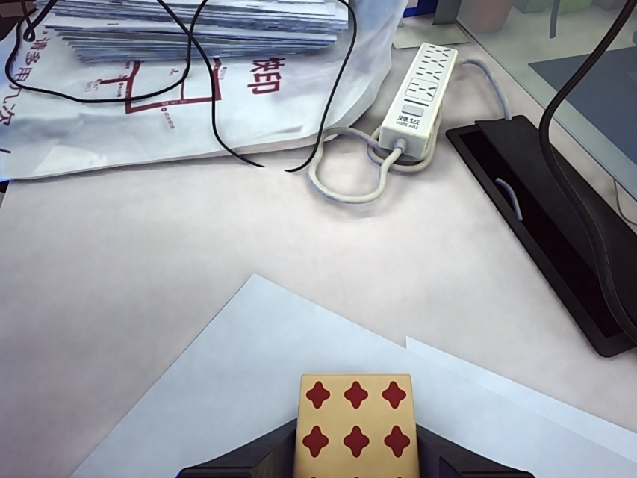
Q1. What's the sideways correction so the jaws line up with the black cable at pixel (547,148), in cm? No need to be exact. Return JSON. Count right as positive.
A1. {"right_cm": 15}

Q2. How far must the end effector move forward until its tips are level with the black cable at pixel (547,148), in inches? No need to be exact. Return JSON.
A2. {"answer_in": 2}

